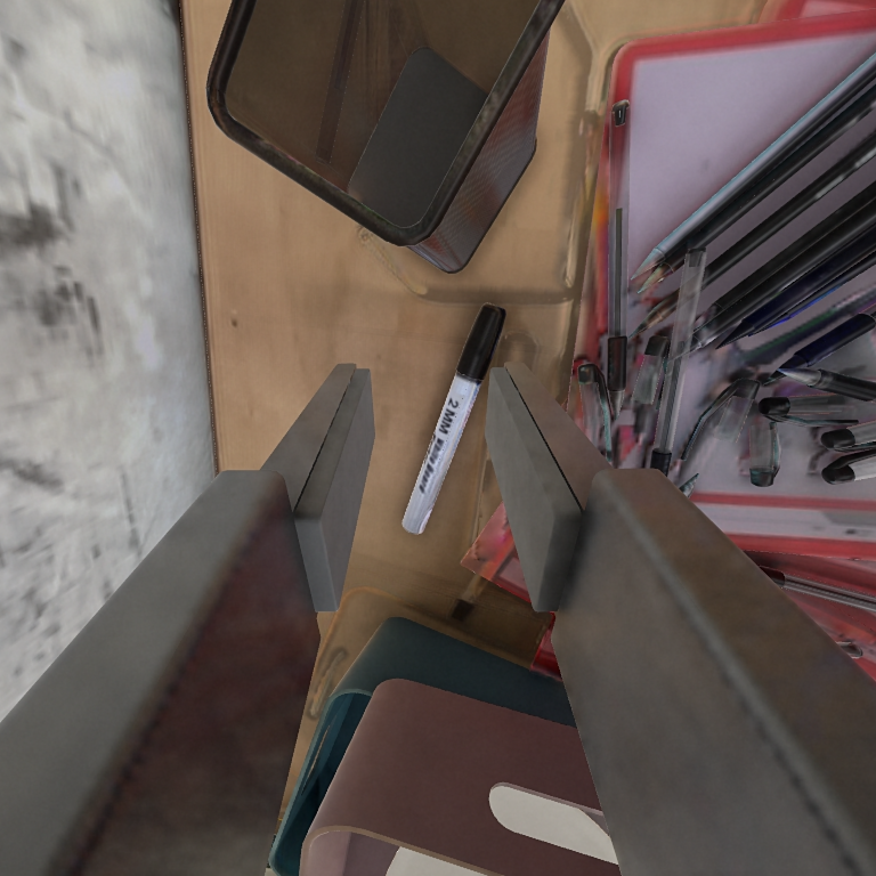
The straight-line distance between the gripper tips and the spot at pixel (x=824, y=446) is 8 inches.
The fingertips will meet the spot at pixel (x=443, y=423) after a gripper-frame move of 0 inches right, 2 inches down and 4 inches forward.
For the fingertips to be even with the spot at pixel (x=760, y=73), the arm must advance 5 inches.
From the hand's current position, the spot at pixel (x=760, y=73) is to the right.
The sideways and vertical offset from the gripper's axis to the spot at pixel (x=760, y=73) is 5 inches right and 3 inches up.
